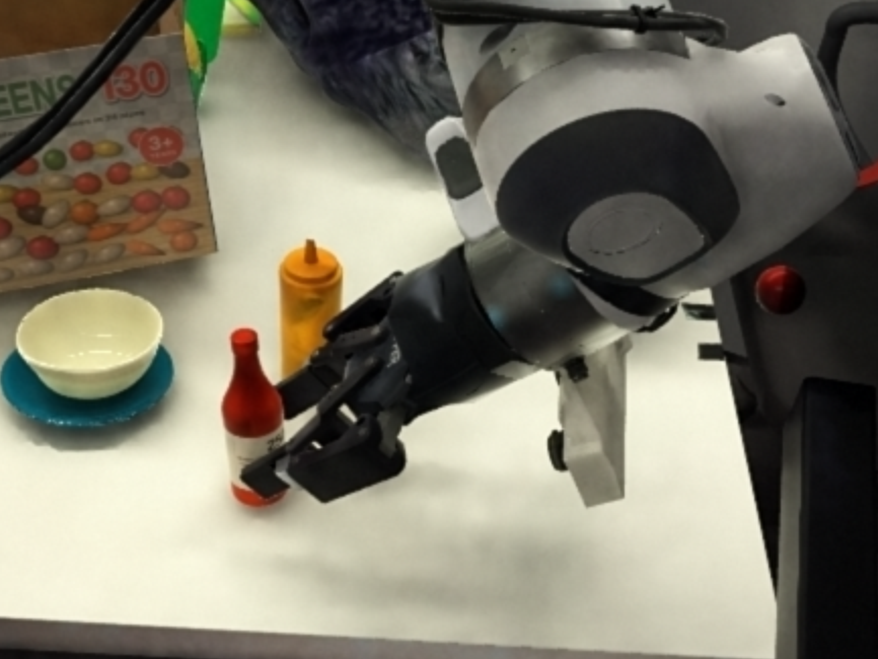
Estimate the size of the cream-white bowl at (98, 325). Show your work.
Physical size ≈ 8.0 cm
Edge pixels: (16, 344), (157, 344)
Size in pixels = 157 − 16 = 141 px
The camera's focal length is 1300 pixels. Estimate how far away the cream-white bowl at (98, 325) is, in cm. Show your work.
Depth = focal length × physical size ÷ size in pixels = 1300 × 8.0 ÷ 141 = 73.8 cm
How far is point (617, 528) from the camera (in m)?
0.749
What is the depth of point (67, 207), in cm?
80.4
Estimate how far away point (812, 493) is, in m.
0.330
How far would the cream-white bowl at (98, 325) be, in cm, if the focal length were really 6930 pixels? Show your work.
Depth = focal length × physical size ÷ size in pixels = 6930 × 8.0 ÷ 141 = 393.2 cm
